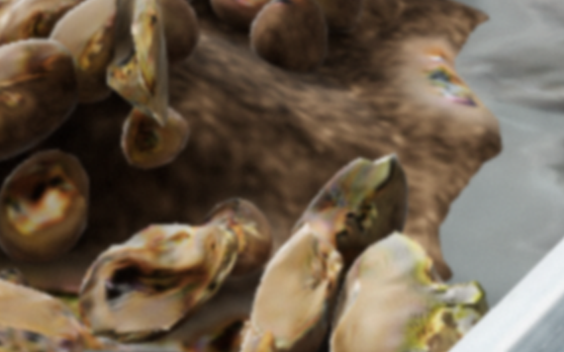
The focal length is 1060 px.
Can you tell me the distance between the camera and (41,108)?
15.78 inches

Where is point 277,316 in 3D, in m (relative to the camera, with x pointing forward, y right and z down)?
(0.360, -0.001, 0.047)

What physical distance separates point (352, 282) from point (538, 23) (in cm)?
31.8

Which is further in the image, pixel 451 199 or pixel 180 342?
pixel 451 199

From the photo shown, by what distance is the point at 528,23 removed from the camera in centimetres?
62.4

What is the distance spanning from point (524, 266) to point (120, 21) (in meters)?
0.19

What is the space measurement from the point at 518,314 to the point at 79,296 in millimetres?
167

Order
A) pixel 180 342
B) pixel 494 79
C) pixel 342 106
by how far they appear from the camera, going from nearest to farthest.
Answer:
pixel 180 342, pixel 342 106, pixel 494 79

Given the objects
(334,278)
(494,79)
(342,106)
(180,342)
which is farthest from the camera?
(494,79)

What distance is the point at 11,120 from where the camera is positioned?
40.0 cm

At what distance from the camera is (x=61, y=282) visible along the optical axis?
414mm

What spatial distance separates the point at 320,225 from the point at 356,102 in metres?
0.15

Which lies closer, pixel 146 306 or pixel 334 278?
pixel 334 278

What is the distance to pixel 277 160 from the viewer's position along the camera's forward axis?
1.491 ft

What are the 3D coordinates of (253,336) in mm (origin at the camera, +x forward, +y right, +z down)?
(356, -9, 53)

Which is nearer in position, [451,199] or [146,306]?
[146,306]

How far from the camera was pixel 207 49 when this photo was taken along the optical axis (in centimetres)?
50.9

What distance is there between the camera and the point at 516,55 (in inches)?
23.11

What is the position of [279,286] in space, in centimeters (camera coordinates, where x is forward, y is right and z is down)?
(36.7, -0.1, 3.8)

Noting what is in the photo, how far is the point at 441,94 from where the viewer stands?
53.7 centimetres

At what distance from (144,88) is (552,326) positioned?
0.543ft

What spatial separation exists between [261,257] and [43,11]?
133 millimetres

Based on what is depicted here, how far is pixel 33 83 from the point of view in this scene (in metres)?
0.40
